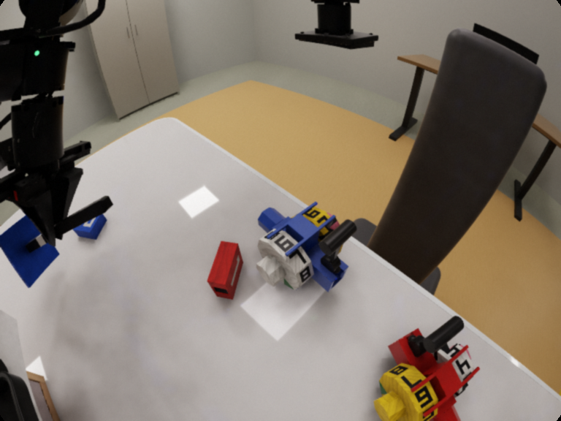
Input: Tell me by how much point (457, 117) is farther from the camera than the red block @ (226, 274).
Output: 6.0 cm
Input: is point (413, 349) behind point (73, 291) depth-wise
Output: No
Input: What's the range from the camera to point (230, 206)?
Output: 33.3 cm
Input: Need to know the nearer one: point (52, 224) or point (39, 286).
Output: Point (52, 224)
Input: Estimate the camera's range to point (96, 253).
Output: 27.4 cm
